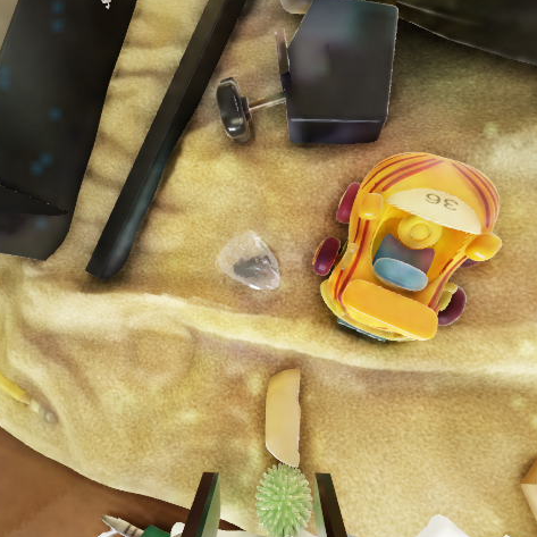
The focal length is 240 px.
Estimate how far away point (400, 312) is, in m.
0.122
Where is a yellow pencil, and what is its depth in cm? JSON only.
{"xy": [1, 383], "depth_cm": 21.2}
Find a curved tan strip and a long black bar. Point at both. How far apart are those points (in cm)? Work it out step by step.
Curved tan strip: pixel (283, 439), depth ≈ 16.2 cm
Long black bar: pixel (156, 145), depth ≈ 19.1 cm
Offset in the image plane ≈ 23.9 cm
Depth offset = 19.1 - 16.2 = 2.9 cm
Straight-line distance = √(offset in the image plane² + depth offset²) = √(23.9² + 2.9²) = 24.1 cm
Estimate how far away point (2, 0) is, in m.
0.166
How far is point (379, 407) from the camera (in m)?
0.172
